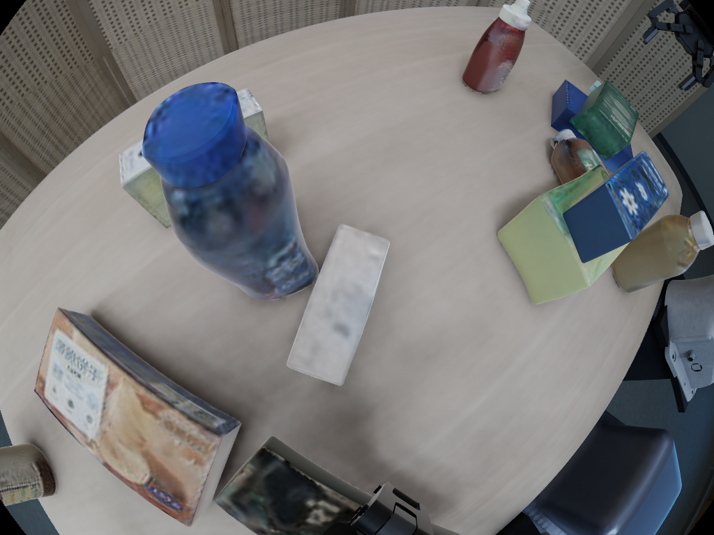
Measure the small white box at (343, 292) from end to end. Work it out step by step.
Actual span ≈ 10.0 cm
Edge pixels: (314, 377), (365, 231)
Span in pixels = √((365 − 314)² + (377 − 231)²) = 155 px
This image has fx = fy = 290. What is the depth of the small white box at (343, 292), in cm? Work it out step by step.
Depth = focal length × actual span / span in pixels = 290 × 10.0 / 155 = 18.7 cm
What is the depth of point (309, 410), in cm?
21.6
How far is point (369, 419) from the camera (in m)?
0.22
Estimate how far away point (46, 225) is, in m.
0.23
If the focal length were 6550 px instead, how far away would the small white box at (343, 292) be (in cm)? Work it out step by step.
Depth = focal length × actual span / span in pixels = 6550 × 10.0 / 155 = 422.6 cm
